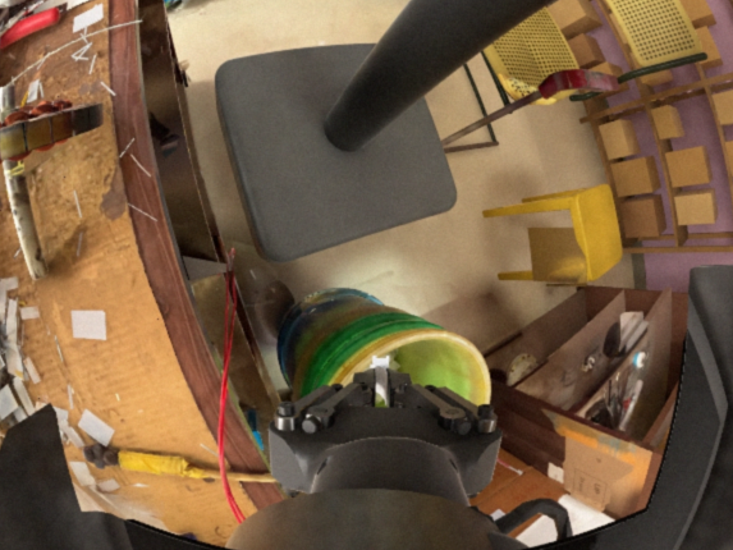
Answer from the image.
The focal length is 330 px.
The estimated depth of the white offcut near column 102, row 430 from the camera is 17.3 centimetres.
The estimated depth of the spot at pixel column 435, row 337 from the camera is 42.2 centimetres.
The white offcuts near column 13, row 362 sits 14.3 centimetres from the camera.
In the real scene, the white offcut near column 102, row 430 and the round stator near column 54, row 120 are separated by 21.2 centimetres, point to point.
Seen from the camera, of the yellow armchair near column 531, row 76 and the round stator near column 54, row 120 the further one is the yellow armchair.
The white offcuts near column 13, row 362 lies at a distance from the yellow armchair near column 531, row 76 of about 112.7 centimetres.
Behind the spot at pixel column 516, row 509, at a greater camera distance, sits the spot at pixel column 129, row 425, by 11.1 centimetres.
